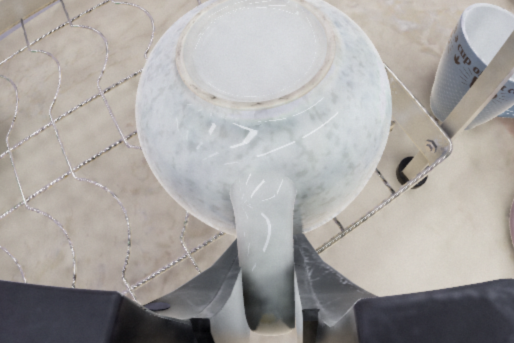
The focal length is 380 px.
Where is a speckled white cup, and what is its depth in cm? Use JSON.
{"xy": [255, 111], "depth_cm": 10.4}
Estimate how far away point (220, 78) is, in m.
0.112
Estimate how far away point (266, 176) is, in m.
0.106
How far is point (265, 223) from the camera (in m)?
0.105
